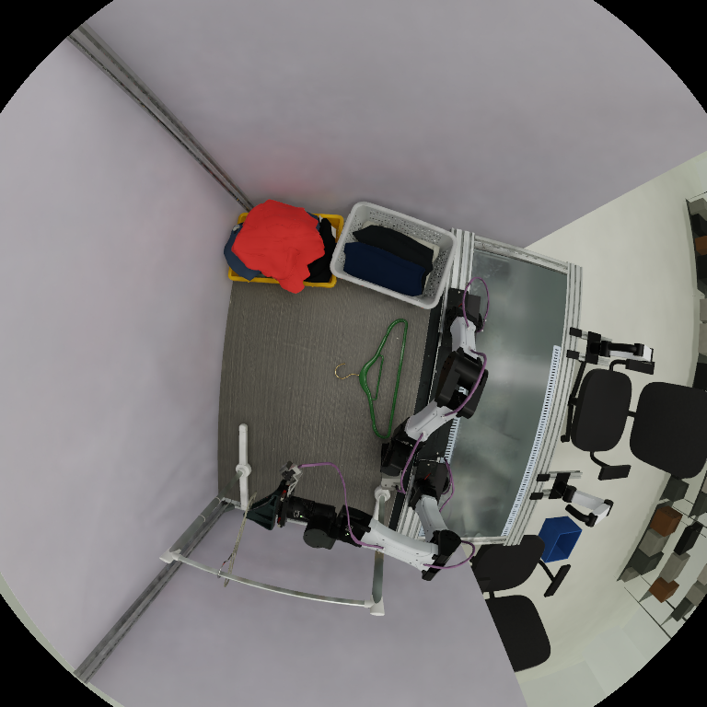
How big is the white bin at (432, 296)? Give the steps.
Real size ≈ 35.4 cm
Edge pixels: (340, 234), (449, 274)
Apparent size = √((449 − 340)² + (274 − 234)²) = 116 px
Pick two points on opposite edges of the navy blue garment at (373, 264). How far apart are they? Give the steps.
Real size ≈ 25.6 cm
Edge pixels: (345, 254), (421, 282)
Apparent size = √((421 − 345)² + (282 − 254)²) = 81 px
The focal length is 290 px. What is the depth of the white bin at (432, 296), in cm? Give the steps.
Distance from the camera = focal length × real size / apparent size = 290 × 35.4 / 116 = 88.5 cm
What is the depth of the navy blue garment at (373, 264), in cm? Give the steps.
Distance from the camera = focal length × real size / apparent size = 290 × 25.6 / 81 = 91.7 cm
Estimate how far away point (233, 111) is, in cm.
42.9
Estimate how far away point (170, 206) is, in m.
0.551
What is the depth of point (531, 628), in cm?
94.4
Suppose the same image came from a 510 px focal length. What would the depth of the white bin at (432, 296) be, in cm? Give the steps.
Distance from the camera = focal length × real size / apparent size = 510 × 35.4 / 116 = 155.6 cm
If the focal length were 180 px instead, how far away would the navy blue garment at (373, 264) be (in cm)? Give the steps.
Distance from the camera = focal length × real size / apparent size = 180 × 25.6 / 81 = 56.9 cm
